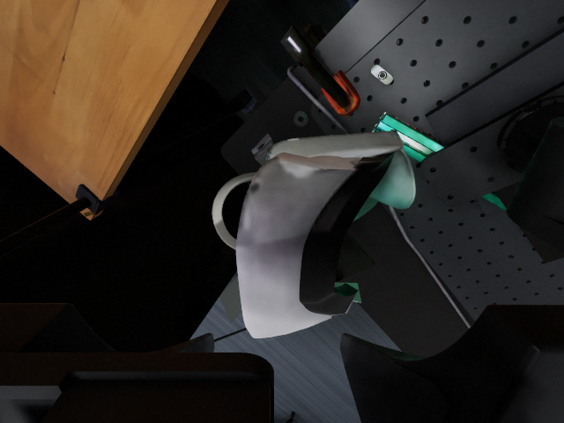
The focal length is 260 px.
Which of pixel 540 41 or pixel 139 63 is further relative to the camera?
pixel 139 63

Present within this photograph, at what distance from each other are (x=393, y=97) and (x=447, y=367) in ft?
0.96

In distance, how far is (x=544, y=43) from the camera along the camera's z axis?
228 mm

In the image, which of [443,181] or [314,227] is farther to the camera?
[443,181]

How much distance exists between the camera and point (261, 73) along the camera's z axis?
1.13 meters

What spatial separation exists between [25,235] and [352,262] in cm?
52.4

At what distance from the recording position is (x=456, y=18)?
0.24 m

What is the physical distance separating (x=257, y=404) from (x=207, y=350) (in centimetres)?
11.8

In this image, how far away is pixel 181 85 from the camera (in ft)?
3.80

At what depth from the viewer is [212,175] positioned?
38.95 inches

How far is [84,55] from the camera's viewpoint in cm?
37.1

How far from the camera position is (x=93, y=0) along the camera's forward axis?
1.077ft

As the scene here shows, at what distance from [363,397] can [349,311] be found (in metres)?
1.78

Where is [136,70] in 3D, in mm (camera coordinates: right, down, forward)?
(-201, -195, 361)

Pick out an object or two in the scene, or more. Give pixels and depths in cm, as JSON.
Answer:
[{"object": "curved white shell", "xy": [284, 256], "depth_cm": 17.2}]

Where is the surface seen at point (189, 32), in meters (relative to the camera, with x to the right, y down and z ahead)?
(-0.112, -0.216, 0.316)

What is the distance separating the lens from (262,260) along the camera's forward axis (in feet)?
0.54

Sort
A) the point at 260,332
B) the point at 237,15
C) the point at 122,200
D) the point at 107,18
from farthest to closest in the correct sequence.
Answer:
the point at 237,15 > the point at 122,200 > the point at 107,18 > the point at 260,332
